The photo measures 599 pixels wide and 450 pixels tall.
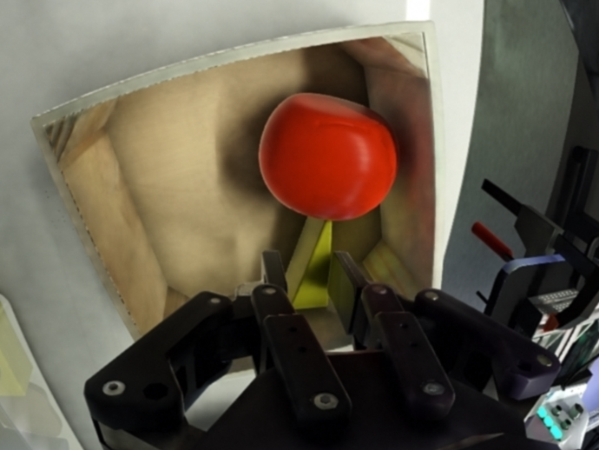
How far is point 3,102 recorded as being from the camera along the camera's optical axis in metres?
0.138

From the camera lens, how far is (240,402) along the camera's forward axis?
0.259 feet

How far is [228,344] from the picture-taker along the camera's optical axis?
0.116m

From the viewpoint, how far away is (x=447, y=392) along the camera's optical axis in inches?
2.93

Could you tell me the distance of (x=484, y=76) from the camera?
108.0cm

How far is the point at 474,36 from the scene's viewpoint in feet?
0.570

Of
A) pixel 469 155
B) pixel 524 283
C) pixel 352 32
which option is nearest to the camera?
pixel 352 32

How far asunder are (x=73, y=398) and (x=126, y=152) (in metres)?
0.206

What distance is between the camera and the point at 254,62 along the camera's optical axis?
156 millimetres

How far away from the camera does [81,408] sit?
0.786ft

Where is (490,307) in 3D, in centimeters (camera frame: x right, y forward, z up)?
(24.1, 42.3, -9.6)

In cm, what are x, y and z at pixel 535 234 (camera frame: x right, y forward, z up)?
(32.0, 44.6, -0.6)

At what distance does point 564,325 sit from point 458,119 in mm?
342

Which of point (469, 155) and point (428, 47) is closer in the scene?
point (428, 47)

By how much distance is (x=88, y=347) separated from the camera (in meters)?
0.213

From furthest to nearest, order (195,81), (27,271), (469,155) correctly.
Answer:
(469,155)
(27,271)
(195,81)

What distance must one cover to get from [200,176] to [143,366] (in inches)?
4.33

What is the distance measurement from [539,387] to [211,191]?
0.518 ft

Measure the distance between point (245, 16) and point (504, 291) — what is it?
1.344 ft

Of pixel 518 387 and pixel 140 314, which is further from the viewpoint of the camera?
pixel 140 314

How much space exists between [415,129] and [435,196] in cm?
2.6

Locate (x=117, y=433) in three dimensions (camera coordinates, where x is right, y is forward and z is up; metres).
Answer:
(-0.041, 0.070, -0.048)

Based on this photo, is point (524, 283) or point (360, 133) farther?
point (524, 283)
